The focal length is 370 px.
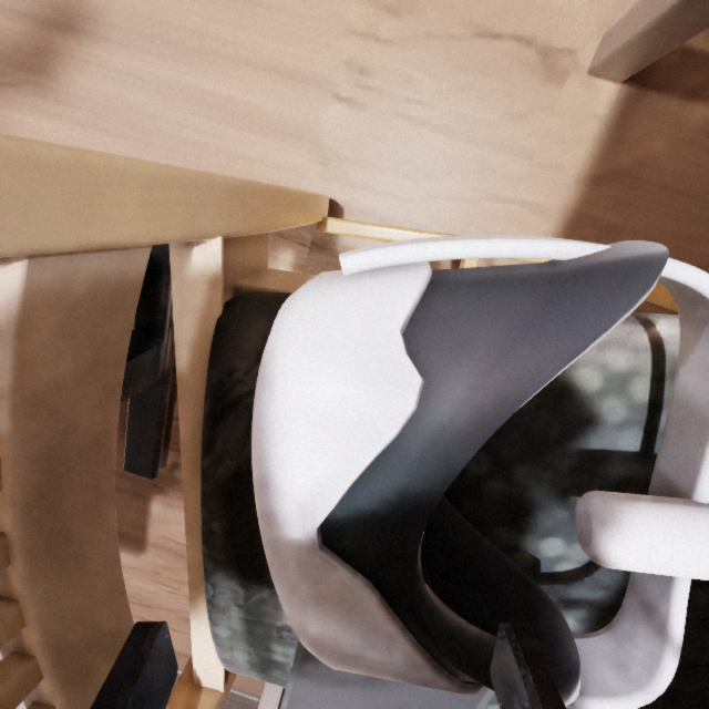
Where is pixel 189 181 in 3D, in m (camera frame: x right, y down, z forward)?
(-0.072, -0.076, 0.162)

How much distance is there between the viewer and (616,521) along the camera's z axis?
0.146 metres

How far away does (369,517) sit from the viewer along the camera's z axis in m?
0.118

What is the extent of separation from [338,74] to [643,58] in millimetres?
391

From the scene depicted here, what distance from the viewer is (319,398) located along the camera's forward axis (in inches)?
4.25

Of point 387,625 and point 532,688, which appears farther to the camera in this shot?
point 387,625

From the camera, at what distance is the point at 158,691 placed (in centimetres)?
9.1

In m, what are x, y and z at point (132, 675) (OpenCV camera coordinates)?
(-0.050, 0.072, 0.083)

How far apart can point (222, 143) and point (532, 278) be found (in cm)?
66.1

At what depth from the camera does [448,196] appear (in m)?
0.598

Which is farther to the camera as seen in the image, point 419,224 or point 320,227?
point 419,224

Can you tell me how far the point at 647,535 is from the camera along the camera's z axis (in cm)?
14.2

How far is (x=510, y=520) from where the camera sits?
0.215 m

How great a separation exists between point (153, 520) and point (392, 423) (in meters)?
1.088

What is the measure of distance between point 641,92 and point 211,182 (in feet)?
2.115

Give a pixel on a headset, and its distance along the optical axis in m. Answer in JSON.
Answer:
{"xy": [356, 371], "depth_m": 0.105}

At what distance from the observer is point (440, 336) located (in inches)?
4.11

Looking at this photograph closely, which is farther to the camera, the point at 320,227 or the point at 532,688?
the point at 320,227
